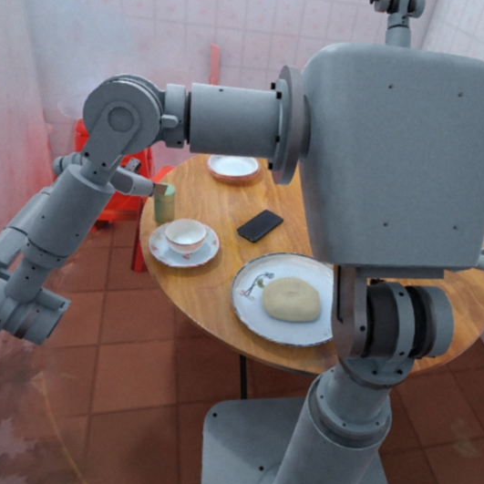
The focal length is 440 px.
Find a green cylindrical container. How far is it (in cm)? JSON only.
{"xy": [159, 209], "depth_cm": 133.6}
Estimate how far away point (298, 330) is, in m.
1.139
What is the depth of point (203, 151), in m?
0.605
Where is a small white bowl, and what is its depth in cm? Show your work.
Location: (188, 242)
Endpoints: (164, 236), (205, 236)
Size in the image = 205 - 164 = 41 px
Physical size: about 12.0 cm
Depth = focal length * physical size / size in the image = 440 * 12.0 / 41 = 128.8 cm
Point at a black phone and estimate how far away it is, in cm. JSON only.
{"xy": [249, 230], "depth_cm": 142.0}
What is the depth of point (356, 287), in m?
0.611
